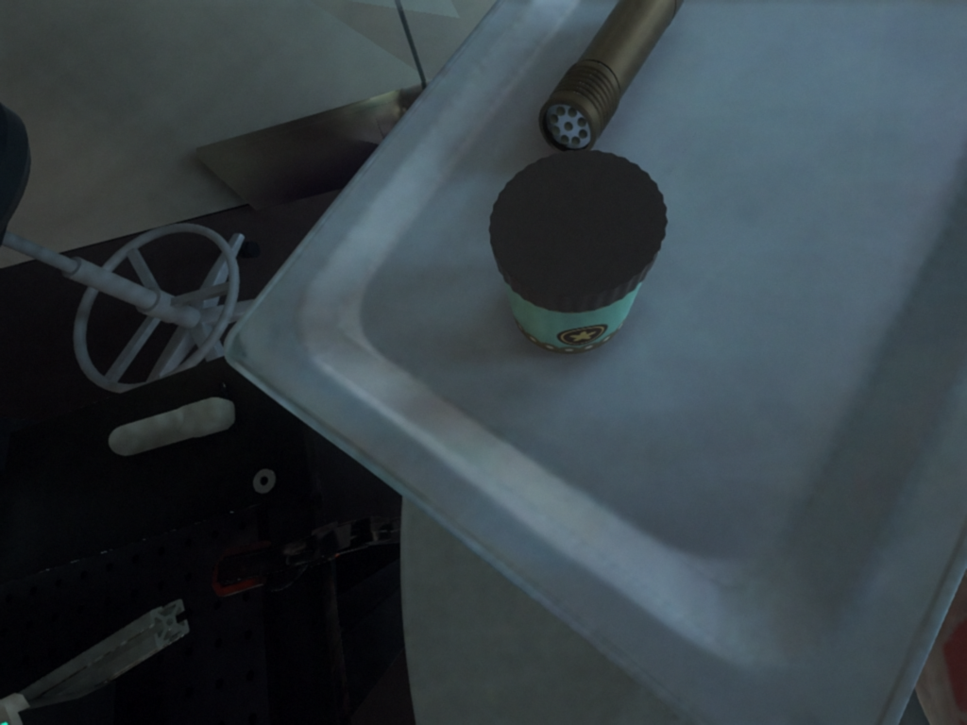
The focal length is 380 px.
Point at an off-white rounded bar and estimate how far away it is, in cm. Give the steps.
Position in the image: (198, 415)
Edge pixels: (120, 454), (234, 404)
Apparent span = √((234 − 120)² + (454 − 404)²) = 124 px
True span ≈ 10.5 cm
Distance = focal length × true span ÷ apparent span = 380 × 10.5 ÷ 124 = 32.2 cm
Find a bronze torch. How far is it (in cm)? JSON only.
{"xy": [589, 98], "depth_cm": 15.0}
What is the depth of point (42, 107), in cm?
102.5
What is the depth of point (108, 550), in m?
0.32
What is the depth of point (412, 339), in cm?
16.3
